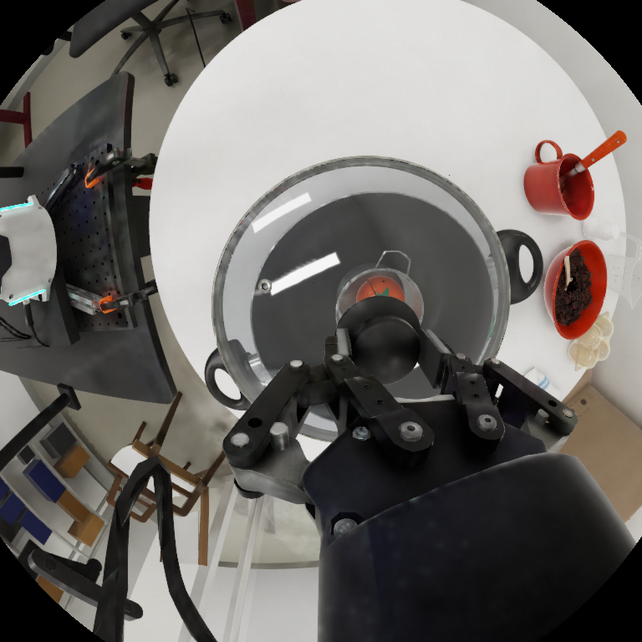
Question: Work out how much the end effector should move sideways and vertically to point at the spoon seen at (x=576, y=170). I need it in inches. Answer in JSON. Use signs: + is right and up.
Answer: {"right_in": 11.8, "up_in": 7.5}

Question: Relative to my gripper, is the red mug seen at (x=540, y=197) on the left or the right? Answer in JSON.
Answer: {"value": "right"}

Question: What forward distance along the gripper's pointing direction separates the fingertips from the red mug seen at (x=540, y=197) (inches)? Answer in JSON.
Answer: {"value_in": 5.7}

